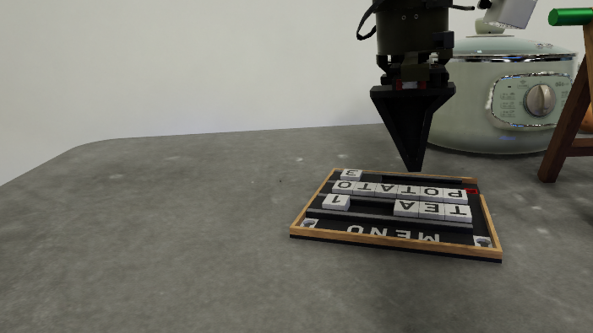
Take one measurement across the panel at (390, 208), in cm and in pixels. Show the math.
Physical size: about 16.6 cm
Endpoints: (310, 199), (492, 221)
Size in pixels = sqrt((492 - 310)^2 + (221 - 199)^2) = 183 px
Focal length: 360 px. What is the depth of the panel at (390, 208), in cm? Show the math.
Distance from the camera = focal length * physical size / size in pixels = 360 * 16.6 / 183 = 32.7 cm
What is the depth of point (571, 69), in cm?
48.0
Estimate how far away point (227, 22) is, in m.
0.644
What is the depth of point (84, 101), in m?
0.636
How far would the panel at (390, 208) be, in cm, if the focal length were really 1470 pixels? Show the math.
Distance from the camera = focal length * physical size / size in pixels = 1470 * 16.6 / 183 = 133.3 cm
